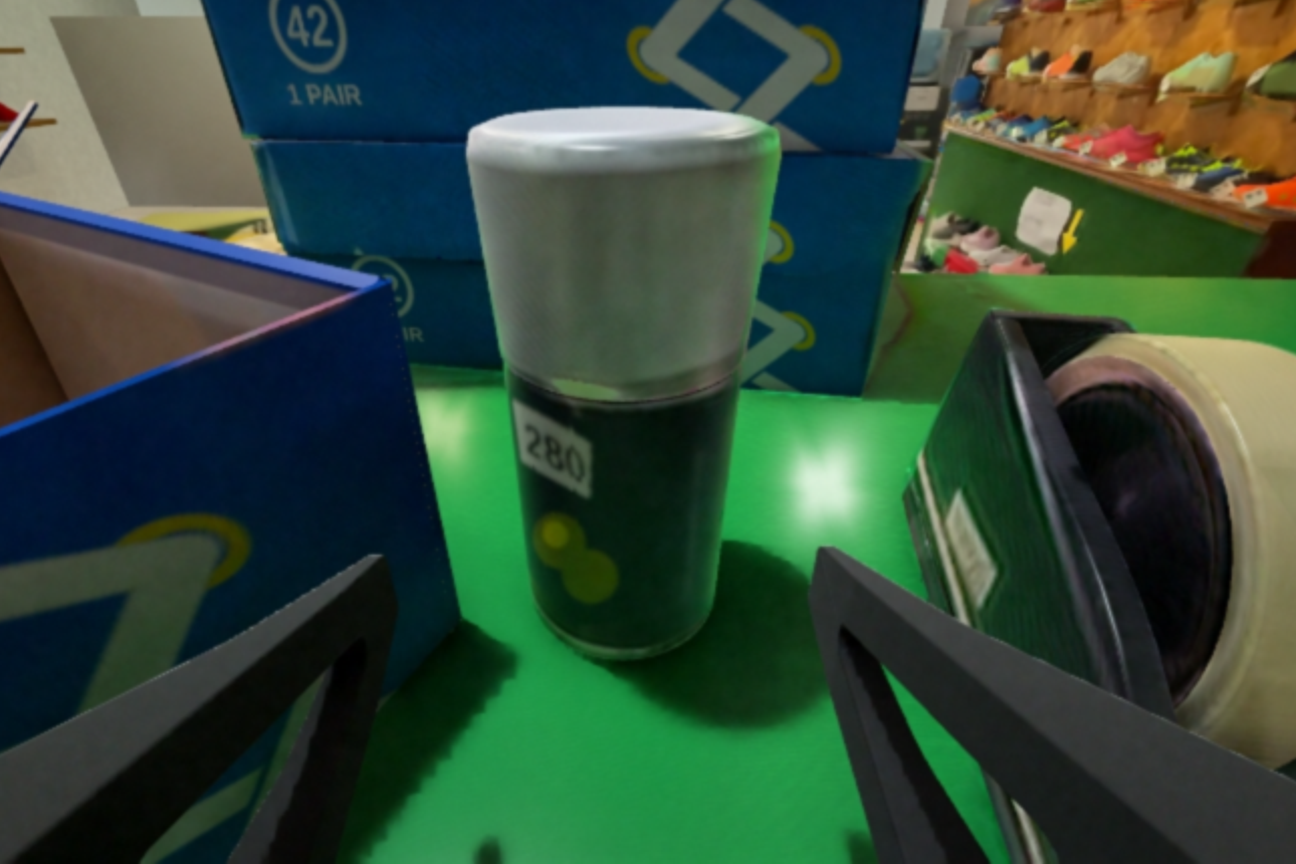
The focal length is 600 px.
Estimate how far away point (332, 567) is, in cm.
14.3
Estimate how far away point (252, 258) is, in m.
0.151
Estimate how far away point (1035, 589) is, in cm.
14.4
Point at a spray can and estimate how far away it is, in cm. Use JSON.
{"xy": [579, 485], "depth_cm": 15.1}
